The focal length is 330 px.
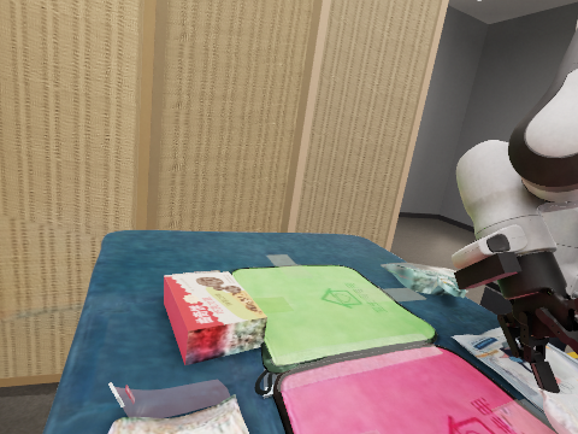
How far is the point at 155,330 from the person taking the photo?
444 mm

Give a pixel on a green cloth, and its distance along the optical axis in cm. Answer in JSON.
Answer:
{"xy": [336, 309], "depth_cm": 55.0}

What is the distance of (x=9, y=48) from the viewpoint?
88.7 cm

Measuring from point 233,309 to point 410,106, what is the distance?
45.55 inches

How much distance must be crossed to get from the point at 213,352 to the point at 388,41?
121.1cm

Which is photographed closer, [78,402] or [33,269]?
[78,402]

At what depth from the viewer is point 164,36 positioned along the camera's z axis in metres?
0.959

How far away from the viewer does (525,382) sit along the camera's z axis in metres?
0.416

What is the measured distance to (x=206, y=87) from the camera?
3.392 ft

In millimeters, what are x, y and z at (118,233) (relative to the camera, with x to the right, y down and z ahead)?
(-383, 37, 765)

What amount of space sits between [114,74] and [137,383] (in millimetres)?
898

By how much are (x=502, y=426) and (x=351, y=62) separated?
1.132 metres

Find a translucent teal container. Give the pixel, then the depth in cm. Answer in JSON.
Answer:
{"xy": [428, 277], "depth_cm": 65.2}

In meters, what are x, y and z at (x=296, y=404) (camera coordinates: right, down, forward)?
(0.009, 0.197, 0.343)

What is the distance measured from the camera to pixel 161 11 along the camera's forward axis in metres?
0.940

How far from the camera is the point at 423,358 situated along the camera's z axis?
44.6cm

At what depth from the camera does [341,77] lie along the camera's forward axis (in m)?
1.164

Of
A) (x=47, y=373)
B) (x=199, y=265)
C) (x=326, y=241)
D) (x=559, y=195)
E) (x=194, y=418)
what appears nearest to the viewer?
(x=194, y=418)

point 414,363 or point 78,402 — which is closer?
point 78,402
